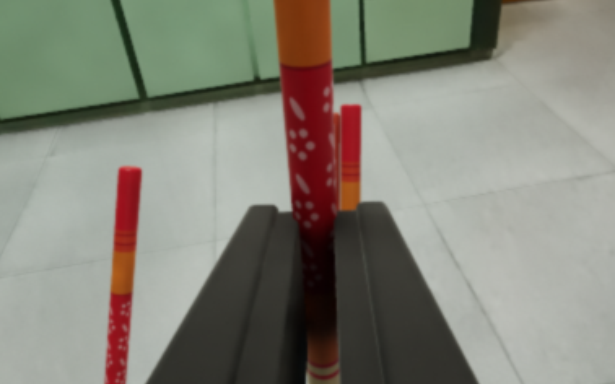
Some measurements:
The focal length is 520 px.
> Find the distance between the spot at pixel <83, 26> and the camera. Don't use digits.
Five feet
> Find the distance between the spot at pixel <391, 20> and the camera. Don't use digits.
Five feet
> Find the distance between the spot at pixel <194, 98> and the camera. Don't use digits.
Five feet
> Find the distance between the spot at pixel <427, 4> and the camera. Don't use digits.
Five feet
